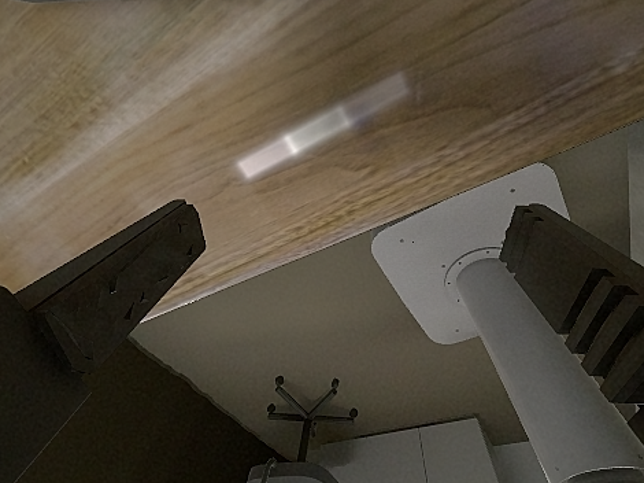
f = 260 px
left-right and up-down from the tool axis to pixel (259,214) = 0.056 meters to the left, then 0.035 meters down
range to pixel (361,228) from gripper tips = 0.084 meters
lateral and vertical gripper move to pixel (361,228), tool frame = 0.004 meters to the right, then 0.042 meters down
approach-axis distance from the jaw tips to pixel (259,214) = 0.073 meters
